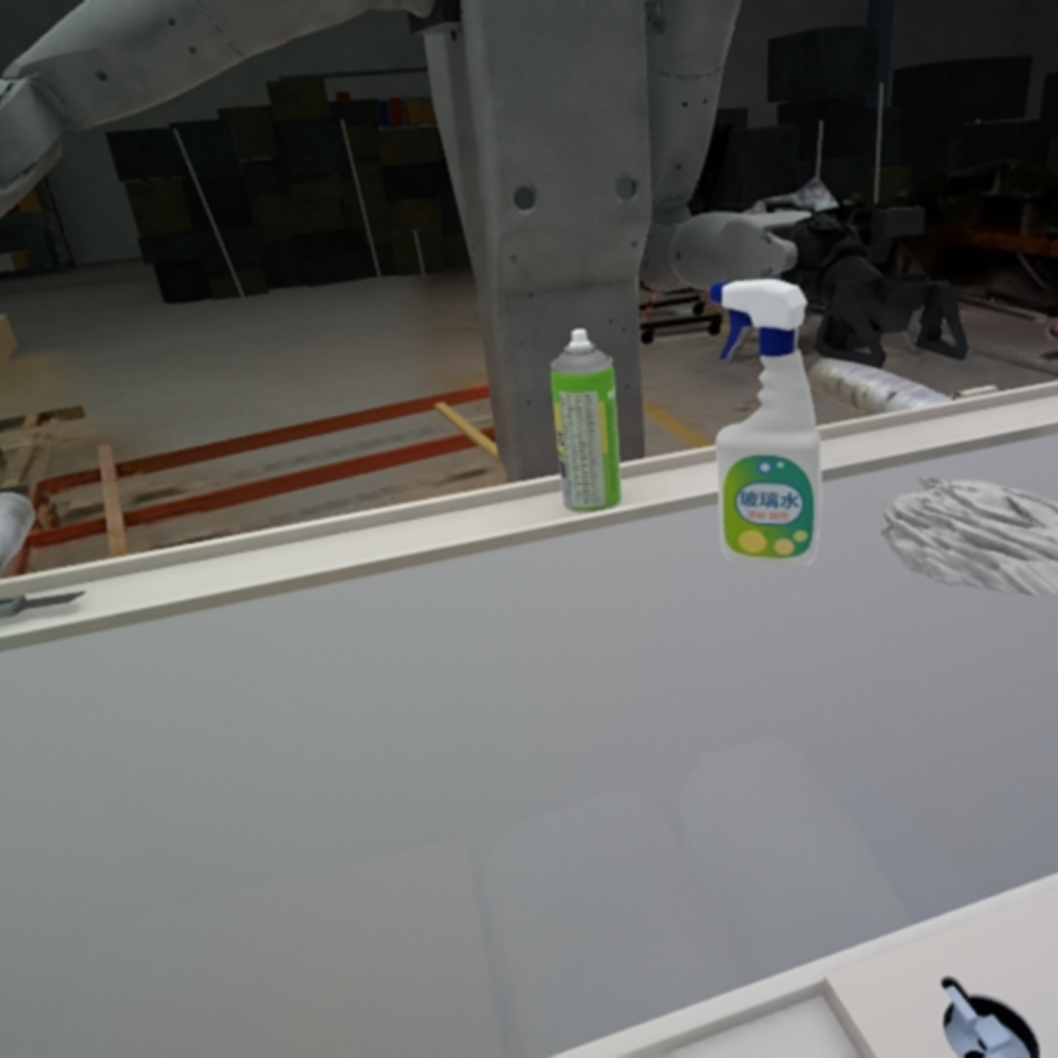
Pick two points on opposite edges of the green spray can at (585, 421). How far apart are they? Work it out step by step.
True size ≈ 6.4 cm
Edges: (555, 424), (616, 418)
Size in pixels = √((616 - 555)² + (424 - 418)²) = 61 px
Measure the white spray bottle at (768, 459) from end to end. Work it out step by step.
True size ≈ 19.0 cm
Edges: (768, 356), (768, 565)
Size in pixels = 565 - 356 = 209 px
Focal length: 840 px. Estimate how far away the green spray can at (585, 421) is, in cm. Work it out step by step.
Distance = focal length · true size / size in pixels = 840 · 6.4 / 61 = 88.1 cm
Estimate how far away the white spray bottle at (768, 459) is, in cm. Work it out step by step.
Distance = focal length · true size / size in pixels = 840 · 19.0 / 209 = 76.4 cm
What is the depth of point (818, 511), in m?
0.742
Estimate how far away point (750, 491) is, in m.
0.740
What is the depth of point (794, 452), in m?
0.714
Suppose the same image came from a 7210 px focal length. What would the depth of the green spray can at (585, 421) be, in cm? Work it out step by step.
Distance = focal length · true size / size in pixels = 7210 · 6.4 / 61 = 756.5 cm
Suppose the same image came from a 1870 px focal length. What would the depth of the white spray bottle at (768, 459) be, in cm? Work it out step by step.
Distance = focal length · true size / size in pixels = 1870 · 19.0 / 209 = 170.0 cm
